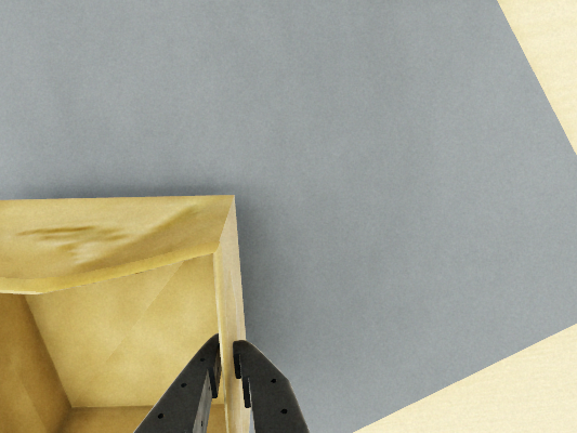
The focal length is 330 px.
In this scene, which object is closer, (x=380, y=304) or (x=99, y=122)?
(x=99, y=122)

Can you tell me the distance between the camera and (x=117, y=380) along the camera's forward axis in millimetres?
176

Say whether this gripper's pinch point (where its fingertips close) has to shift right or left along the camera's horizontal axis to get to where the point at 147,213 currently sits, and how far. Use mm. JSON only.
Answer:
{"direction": "left", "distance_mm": 44}

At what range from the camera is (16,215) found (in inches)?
4.76

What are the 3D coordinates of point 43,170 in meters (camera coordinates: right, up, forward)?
(-0.107, 0.020, 0.143)

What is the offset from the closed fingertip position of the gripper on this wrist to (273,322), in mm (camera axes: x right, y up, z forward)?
(-1, -16, 69)

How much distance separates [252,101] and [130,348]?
0.440ft

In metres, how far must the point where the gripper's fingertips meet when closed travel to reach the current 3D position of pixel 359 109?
0.095

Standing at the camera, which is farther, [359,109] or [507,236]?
[507,236]

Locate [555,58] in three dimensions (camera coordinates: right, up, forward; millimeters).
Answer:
(103, 61, 133)

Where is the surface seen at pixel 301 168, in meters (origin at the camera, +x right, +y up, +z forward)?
(0.006, 0.021, 0.147)

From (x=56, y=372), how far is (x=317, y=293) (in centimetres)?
14.3

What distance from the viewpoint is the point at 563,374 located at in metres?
0.223

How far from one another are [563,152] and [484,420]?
200mm

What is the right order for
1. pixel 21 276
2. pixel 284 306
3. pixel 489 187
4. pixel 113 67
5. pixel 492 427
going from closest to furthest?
pixel 21 276 → pixel 113 67 → pixel 489 187 → pixel 284 306 → pixel 492 427

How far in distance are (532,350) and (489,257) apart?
0.087 metres

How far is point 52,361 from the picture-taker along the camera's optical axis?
0.168 m

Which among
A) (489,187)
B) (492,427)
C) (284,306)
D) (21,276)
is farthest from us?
(492,427)

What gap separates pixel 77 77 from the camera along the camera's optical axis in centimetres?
12.6

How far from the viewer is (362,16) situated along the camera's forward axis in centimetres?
12.1

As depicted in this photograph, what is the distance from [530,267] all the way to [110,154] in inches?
8.31

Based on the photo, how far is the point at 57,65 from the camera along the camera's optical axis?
0.124 meters

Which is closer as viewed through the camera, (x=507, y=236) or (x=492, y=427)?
(x=507, y=236)

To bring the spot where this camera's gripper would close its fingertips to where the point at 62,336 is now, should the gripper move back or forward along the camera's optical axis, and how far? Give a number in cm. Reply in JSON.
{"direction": "forward", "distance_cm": 4.0}

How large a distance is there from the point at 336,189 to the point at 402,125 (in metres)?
0.038

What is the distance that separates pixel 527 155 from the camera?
0.148m

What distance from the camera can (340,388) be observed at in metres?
0.219
